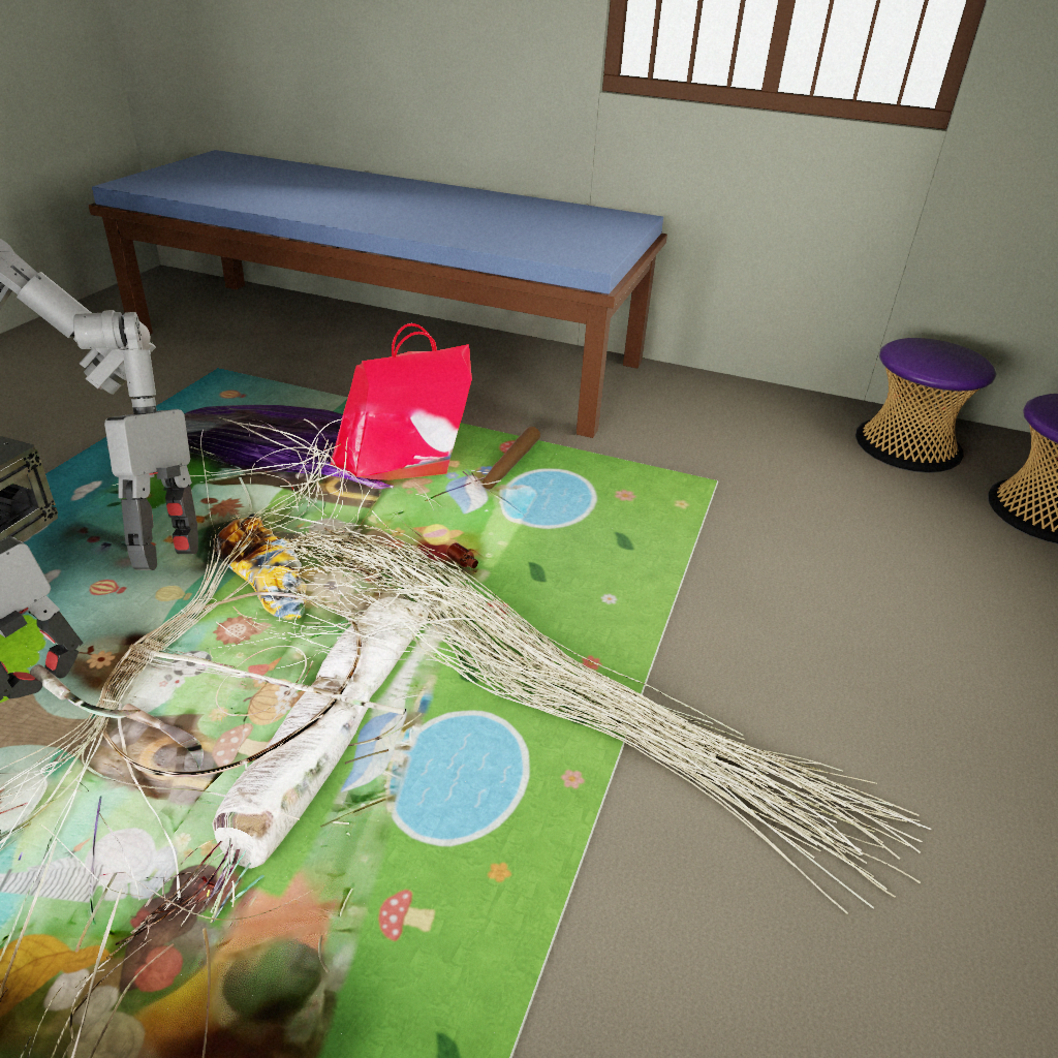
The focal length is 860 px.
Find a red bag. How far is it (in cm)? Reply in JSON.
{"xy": [421, 405], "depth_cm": 236.4}
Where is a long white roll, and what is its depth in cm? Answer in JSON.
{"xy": [289, 764], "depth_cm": 156.6}
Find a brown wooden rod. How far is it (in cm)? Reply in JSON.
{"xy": [520, 453], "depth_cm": 261.4}
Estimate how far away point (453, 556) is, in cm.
218.7
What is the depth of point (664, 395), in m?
3.084
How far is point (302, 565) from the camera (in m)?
2.173
